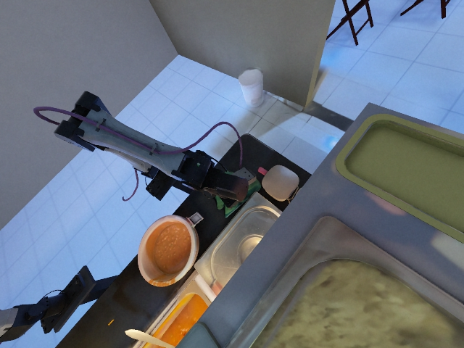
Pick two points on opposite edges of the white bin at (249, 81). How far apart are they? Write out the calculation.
Real size ≈ 21.6 cm
Edge pixels: (241, 87), (263, 87)
Size in the image = 263 - 241 = 22 px
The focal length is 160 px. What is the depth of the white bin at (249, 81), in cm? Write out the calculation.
Distance = focal length · real size / size in the image = 160 · 21.6 / 22 = 157.1 cm
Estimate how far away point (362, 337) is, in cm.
13.0
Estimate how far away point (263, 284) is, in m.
0.156
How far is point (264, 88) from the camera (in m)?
1.796
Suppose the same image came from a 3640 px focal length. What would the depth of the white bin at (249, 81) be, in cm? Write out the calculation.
Distance = focal length · real size / size in the image = 3640 · 21.6 / 22 = 3573.8 cm
